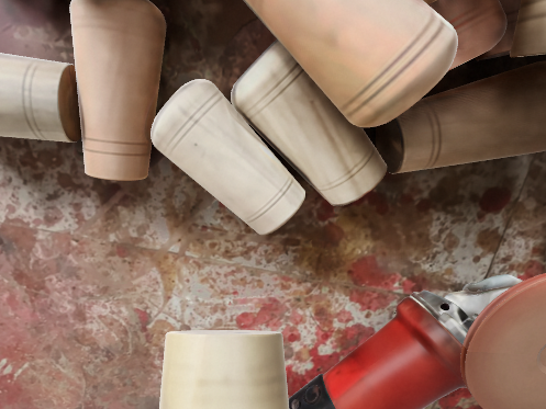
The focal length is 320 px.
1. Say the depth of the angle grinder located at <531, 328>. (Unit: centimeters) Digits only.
24.4
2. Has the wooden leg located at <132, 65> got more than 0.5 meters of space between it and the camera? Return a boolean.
False
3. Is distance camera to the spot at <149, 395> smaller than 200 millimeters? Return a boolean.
False
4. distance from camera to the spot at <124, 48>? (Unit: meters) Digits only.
0.209
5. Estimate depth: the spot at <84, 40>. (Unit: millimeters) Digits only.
205
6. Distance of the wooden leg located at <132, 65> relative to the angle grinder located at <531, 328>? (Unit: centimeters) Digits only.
32.9
